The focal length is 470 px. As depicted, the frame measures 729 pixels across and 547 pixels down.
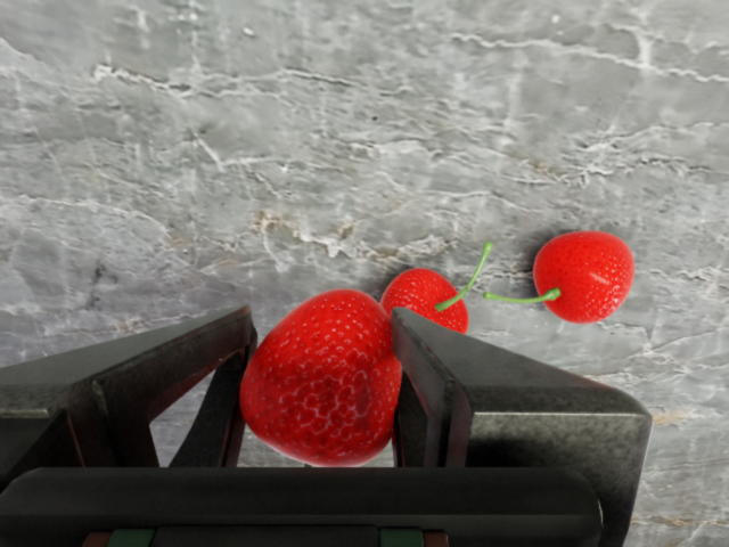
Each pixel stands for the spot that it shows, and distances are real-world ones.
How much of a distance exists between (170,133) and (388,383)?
137 millimetres

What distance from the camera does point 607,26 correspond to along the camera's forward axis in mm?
164

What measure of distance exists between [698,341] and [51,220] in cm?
30.9

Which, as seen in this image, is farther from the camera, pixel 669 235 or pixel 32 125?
pixel 669 235

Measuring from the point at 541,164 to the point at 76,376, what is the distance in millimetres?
179

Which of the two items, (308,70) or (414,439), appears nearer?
(414,439)

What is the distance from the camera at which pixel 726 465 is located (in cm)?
28.6

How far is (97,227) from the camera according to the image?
205 mm

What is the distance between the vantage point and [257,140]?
0.608 feet

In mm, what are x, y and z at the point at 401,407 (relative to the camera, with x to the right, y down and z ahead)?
(9, 31, 109)

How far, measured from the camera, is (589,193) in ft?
0.643

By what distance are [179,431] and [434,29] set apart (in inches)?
9.64

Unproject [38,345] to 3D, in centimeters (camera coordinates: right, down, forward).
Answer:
(-16.6, 3.7, 24.0)

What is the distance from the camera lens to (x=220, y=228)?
0.205m

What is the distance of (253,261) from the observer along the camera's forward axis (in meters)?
0.214

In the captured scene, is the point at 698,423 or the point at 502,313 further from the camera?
the point at 698,423

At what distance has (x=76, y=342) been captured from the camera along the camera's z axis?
23.8 cm
